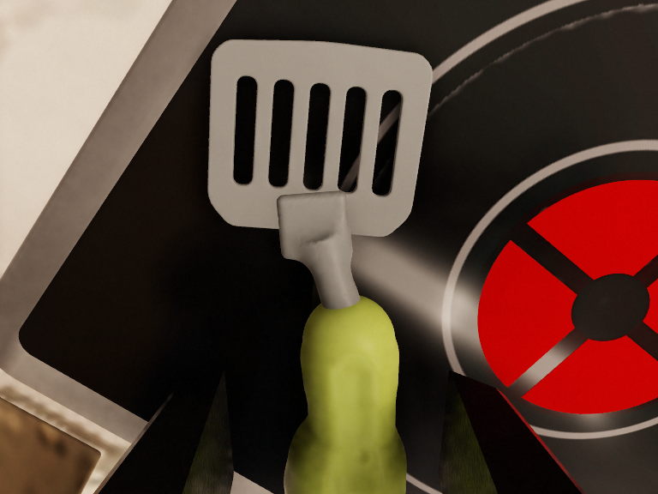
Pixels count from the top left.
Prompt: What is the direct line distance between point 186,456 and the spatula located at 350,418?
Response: Roughly 2.8cm.

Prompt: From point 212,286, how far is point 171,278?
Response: About 0.8cm.

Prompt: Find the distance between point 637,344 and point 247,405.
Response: Roughly 7.8cm in a straight line.

